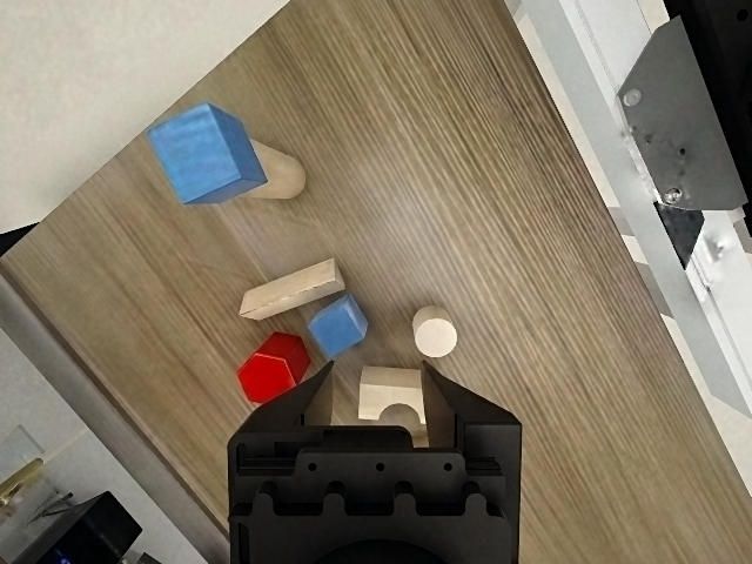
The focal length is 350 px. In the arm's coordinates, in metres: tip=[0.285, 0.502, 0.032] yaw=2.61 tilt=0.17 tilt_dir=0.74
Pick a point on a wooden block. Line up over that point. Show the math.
Wooden block: at (393, 389)
Spot straight below the gripper: (382, 326)
Error right in the image ≈ 0.009 m
Error up in the image ≈ -0.037 m
Image right, in the arm's axes = (cos(yaw), sin(yaw)) = (cos(2.61), sin(2.61)) = (-0.862, 0.507)
Image up, in the arm's axes = (-sin(yaw), cos(yaw)) = (-0.507, -0.862)
Move = error right × image right + error up × image up = 0.009 × (-0.862, 0.507) + (-0.037) × (-0.507, -0.862) = (0.011, 0.036) m
New position = tip + move = (0.285, 0.502) + (0.011, 0.036) = (0.296, 0.538) m
Distance to move = √(0.011² + 0.036²) = 0.038 m
Lined up already (within 0.02 m)? 0.038 ≥ 0.02, so no
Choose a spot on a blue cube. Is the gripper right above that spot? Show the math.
Blue cube: at (351, 327)
Spot straight below the gripper: (382, 326)
Error right in the image ≈ -0.020 m
Error up in the image ≈ 0.010 m
Image right, in the arm's axes = (cos(yaw), sin(yaw)) = (cos(2.61), sin(2.61)) = (-0.862, 0.507)
Image up, in the arm's axes = (-sin(yaw), cos(yaw)) = (-0.507, -0.862)
Move = error right × image right + error up × image up = -0.020 × (-0.862, 0.507) + 0.010 × (-0.507, -0.862) = (0.012, -0.019) m
New position = tip + move = (0.285, 0.502) + (0.012, -0.019) = (0.297, 0.483) m
Distance to move = √(0.012² + (-0.019)²) = 0.022 m
Lined up (within 0.02 m)? 0.022 ≥ 0.02, so no
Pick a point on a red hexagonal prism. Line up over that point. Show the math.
Red hexagonal prism: at (264, 374)
Spot straight below the gripper: (382, 326)
Error right in the image ≈ -0.079 m
Error up in the image ≈ -0.021 m
Image right, in the arm's axes = (cos(yaw), sin(yaw)) = (cos(2.61), sin(2.61)) = (-0.862, 0.507)
Image up, in the arm's axes = (-sin(yaw), cos(yaw)) = (-0.507, -0.862)
Move = error right × image right + error up × image up = -0.079 × (-0.862, 0.507) + (-0.021) × (-0.507, -0.862) = (0.079, -0.022) m
New position = tip + move = (0.285, 0.502) + (0.079, -0.022) = (0.364, 0.480) m
Distance to move = √(0.079² + (-0.022)²) = 0.082 m
Lined up already (within 0.02 m)? 0.082 ≥ 0.02, so no
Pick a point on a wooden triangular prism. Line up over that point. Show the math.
Wooden triangular prism: at (314, 287)
Spot straight below the gripper: (382, 326)
Error right in the image ≈ -0.047 m
Error up in the image ≈ 0.036 m
Image right, in the arm's axes = (cos(yaw), sin(yaw)) = (cos(2.61), sin(2.61)) = (-0.862, 0.507)
Image up, in the arm's axes = (-sin(yaw), cos(yaw)) = (-0.507, -0.862)
Move = error right × image right + error up × image up = -0.047 × (-0.862, 0.507) + 0.036 × (-0.507, -0.862) = (0.022, -0.055) m
New position = tip + move = (0.285, 0.502) + (0.022, -0.055) = (0.307, 0.447) m
Distance to move = √(0.022² + (-0.055)²) = 0.059 m
Lined up already (within 0.02 m)? 0.059 ≥ 0.02, so no
